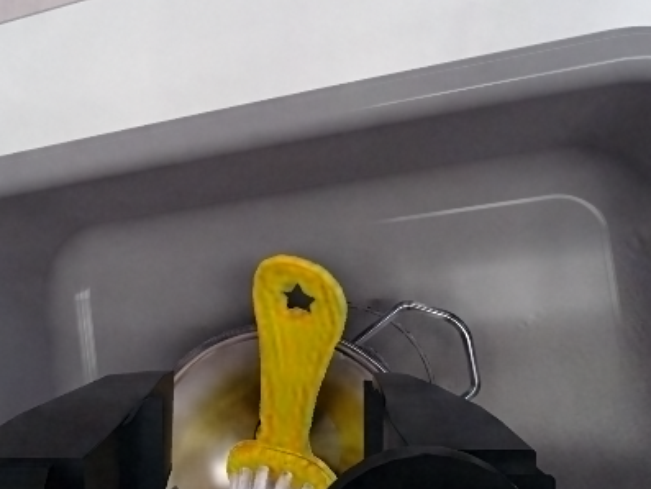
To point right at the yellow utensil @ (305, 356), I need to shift 1.0cm right and 0.1cm up.
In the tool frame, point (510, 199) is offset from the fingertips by 8.0cm right, 5.0cm up and 8.3cm forward.
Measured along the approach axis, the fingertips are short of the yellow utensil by 6.1cm.
